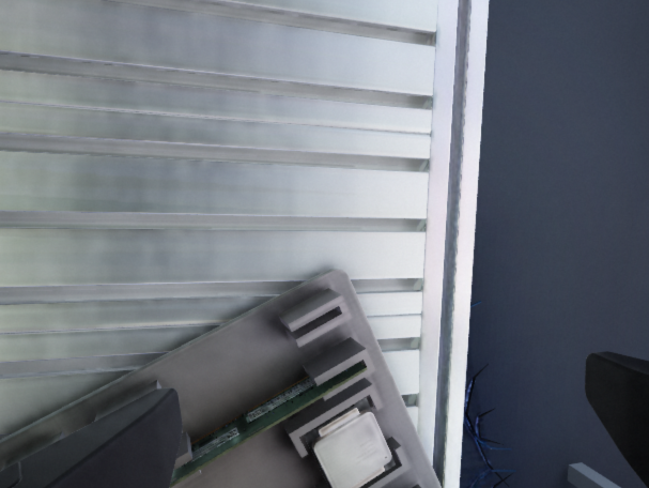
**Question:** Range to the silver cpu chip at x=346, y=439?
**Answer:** 29.9 cm

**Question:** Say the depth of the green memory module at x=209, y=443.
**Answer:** 27.4 cm

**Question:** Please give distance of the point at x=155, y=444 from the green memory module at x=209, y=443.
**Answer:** 20.3 cm

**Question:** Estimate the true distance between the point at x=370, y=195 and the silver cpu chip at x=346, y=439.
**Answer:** 15.1 cm

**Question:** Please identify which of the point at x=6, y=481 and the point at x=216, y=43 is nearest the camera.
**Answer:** the point at x=6, y=481

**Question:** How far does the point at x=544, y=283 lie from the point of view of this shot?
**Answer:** 139.7 cm

